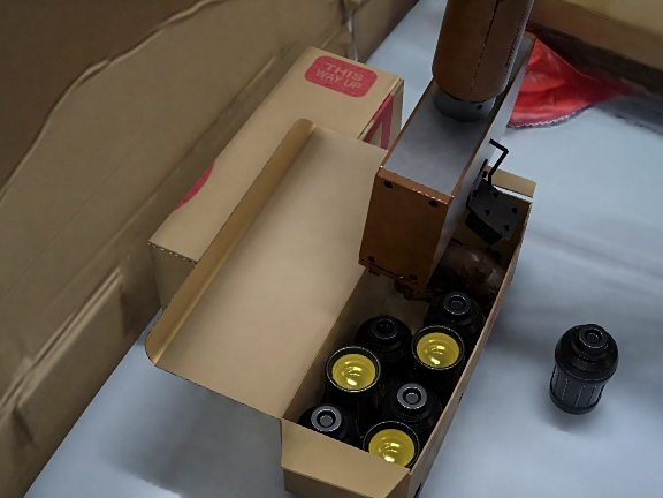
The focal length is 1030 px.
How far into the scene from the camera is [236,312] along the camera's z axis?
0.620 m

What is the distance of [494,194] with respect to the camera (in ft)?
2.142

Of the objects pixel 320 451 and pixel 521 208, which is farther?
pixel 521 208

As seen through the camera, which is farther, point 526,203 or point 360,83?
point 360,83

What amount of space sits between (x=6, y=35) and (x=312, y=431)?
0.263 m

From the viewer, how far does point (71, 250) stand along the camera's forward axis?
24.93 inches

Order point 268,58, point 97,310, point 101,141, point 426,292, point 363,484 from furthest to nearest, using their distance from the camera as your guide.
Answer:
1. point 268,58
2. point 426,292
3. point 97,310
4. point 101,141
5. point 363,484

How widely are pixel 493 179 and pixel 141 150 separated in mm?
235

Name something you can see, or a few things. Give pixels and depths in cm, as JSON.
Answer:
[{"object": "small black flashlight", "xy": [577, 359], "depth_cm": 63.8}]

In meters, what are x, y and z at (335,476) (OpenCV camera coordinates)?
(0.002, 0.118, 0.535)

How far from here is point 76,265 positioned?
641 millimetres

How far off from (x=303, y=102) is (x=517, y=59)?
7.04 inches

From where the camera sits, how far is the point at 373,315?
28.02 inches

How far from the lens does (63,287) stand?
0.635 metres

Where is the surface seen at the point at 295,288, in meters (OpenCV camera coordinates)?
(-0.022, 0.024, 0.633)

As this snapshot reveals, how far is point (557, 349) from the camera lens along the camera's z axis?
0.651 m

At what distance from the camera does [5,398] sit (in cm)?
60.7

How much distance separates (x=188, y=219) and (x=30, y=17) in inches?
6.89
